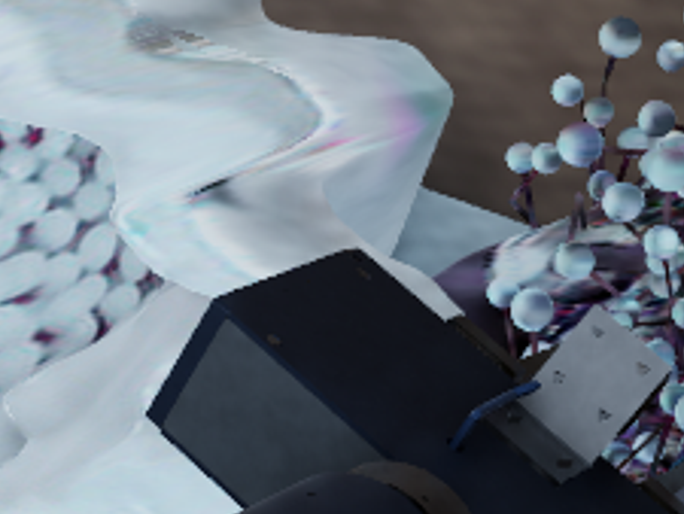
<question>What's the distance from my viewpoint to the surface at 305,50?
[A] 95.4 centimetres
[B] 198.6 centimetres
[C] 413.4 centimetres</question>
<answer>A</answer>
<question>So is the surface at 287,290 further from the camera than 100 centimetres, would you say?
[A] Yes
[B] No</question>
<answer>B</answer>
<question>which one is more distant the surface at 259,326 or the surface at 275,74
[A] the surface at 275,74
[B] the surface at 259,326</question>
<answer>A</answer>
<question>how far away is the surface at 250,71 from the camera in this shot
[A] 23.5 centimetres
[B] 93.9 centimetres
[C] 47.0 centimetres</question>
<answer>B</answer>
